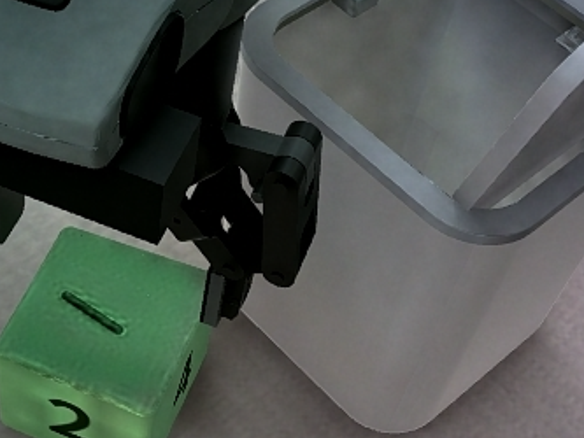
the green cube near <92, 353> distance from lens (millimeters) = 478
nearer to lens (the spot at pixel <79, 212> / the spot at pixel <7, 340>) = spot at pixel <79, 212>
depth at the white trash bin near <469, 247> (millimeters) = 424
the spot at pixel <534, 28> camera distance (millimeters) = 530
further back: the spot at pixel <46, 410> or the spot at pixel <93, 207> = spot at pixel <46, 410>
